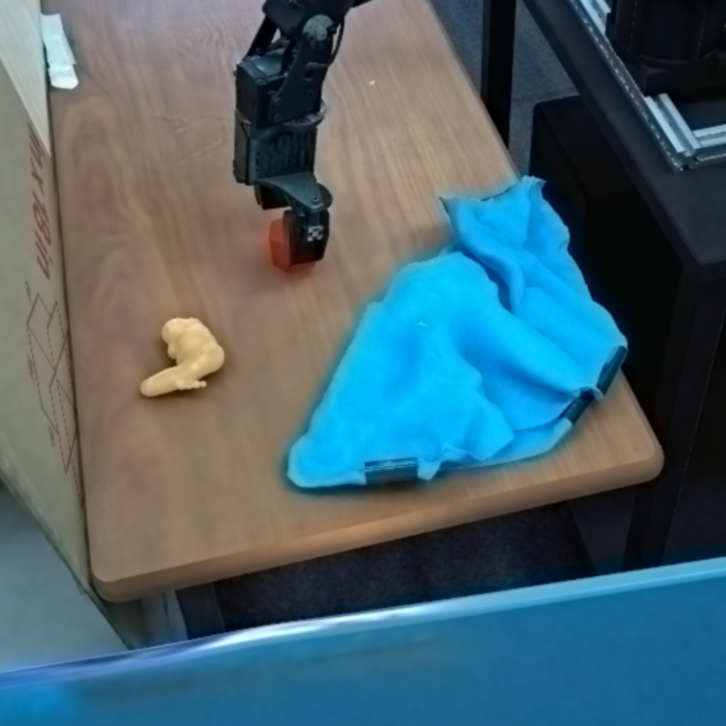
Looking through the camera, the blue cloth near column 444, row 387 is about 726 millimeters away.
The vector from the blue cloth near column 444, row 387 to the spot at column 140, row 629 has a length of 246 millimeters.
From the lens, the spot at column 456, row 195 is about 867 millimeters away.
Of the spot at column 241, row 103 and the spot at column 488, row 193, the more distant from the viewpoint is the spot at column 488, row 193.
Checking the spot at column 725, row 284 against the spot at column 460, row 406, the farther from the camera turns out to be the spot at column 725, row 284.
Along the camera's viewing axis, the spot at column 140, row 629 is 769 millimeters out.
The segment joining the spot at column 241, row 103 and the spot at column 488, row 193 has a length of 226 millimeters.
